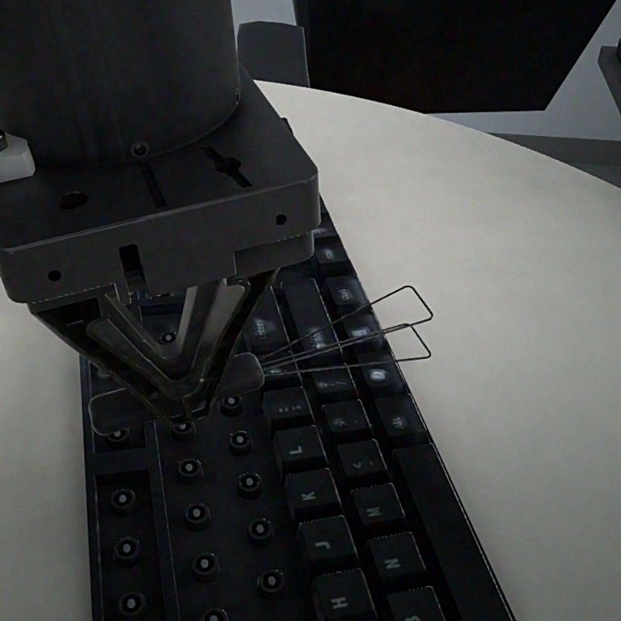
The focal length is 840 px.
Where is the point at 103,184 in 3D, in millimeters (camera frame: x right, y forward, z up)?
(-41, 166, 25)

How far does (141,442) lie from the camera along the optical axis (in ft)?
0.99

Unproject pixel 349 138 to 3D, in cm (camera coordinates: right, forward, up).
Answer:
(2.4, 50.6, 10.4)

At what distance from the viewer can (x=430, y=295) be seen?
0.39 m

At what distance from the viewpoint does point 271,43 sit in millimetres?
937

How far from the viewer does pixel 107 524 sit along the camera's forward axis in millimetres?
274

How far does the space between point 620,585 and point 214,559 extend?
0.14 meters

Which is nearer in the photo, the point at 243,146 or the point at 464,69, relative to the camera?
the point at 243,146

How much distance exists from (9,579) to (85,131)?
0.17 meters

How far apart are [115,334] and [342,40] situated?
2.787 ft

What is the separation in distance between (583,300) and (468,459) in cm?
11.9

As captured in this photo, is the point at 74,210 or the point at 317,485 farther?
the point at 317,485

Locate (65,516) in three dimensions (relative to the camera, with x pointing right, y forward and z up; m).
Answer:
(-0.086, 0.295, -0.072)

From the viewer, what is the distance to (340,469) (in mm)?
285

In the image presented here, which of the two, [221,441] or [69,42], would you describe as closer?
[69,42]

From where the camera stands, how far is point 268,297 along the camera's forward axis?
0.35m

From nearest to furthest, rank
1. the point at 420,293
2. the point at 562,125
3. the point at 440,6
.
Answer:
the point at 420,293 → the point at 440,6 → the point at 562,125

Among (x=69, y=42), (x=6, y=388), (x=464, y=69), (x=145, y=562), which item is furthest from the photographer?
(x=464, y=69)

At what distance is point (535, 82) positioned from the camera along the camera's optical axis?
3.534 ft

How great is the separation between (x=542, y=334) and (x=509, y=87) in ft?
2.57

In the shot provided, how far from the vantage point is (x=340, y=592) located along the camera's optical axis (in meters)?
0.24

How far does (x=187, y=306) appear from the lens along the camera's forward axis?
0.25 metres

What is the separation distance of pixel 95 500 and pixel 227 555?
0.155 feet
